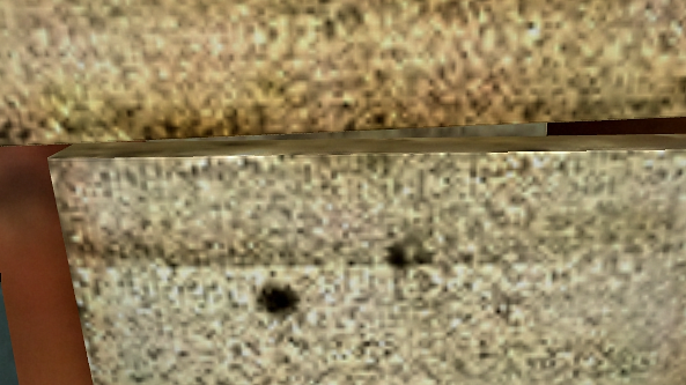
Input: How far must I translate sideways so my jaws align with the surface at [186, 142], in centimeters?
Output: It's 2.2cm to the left.
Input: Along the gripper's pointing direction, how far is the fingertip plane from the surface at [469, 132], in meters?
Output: About 0.010m, forward only.
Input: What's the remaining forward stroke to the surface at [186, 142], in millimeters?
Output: Roughly 8mm ahead of the tips.
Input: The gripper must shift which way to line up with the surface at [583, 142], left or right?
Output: Should be right.
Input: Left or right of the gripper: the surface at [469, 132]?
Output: It's right for the surface at [469, 132].
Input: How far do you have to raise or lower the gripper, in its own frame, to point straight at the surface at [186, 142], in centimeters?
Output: Go 1.6cm up.
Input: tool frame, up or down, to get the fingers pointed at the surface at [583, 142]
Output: The gripper should go up.
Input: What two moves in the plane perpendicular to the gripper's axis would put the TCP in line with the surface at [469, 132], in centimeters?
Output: It's 1.0cm to the right and 1.7cm up.
